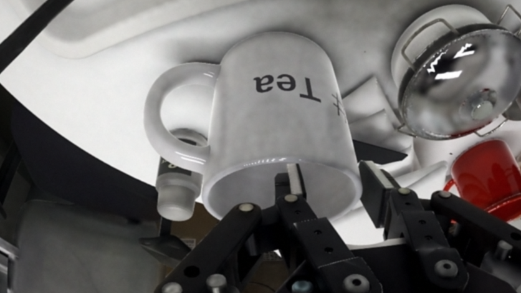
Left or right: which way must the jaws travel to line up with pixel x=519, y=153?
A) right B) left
A) right
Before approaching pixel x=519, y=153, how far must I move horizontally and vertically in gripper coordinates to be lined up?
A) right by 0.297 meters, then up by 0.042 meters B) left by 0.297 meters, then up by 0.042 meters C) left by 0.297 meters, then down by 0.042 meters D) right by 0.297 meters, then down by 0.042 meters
D) right by 0.297 meters, then down by 0.042 meters
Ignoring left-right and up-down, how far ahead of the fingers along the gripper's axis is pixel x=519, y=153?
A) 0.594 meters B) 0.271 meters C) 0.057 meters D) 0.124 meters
D) 0.124 meters
